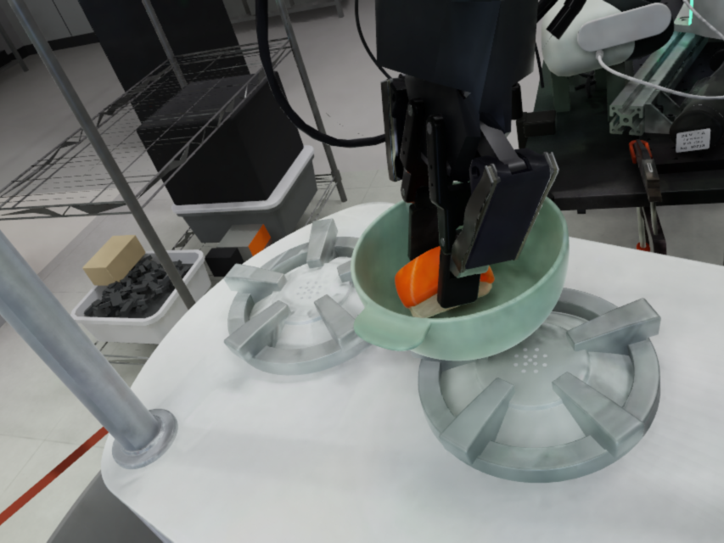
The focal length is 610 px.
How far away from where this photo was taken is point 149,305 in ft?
5.703

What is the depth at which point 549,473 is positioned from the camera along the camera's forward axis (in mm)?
295

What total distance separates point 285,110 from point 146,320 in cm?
140.3

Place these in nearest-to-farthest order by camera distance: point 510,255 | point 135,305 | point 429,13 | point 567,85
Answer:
point 429,13, point 510,255, point 567,85, point 135,305

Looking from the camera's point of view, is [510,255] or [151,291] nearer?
[510,255]

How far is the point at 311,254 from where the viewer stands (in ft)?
1.503

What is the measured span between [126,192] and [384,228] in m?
1.028

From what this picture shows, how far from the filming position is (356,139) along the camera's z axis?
1.232ft

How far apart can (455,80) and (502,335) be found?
0.406 feet

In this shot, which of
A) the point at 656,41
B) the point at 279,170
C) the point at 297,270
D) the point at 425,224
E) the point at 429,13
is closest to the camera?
the point at 429,13

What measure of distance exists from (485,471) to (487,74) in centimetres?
19.4

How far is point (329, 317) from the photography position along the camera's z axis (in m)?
0.397

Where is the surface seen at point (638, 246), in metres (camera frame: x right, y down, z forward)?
(0.373, -0.034, 0.817)

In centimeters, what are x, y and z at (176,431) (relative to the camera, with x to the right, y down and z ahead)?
(-11.9, 10.2, 39.3)

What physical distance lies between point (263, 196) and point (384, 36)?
1.615 m

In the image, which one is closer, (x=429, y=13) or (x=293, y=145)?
(x=429, y=13)

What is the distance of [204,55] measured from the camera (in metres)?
2.010

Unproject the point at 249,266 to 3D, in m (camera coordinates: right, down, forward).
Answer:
(-0.085, -0.004, 0.465)

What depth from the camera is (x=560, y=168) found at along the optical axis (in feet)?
2.505

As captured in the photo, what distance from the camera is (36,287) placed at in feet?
1.022

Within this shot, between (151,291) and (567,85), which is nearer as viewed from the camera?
(567,85)

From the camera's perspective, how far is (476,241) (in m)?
0.270

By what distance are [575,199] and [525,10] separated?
1.645ft
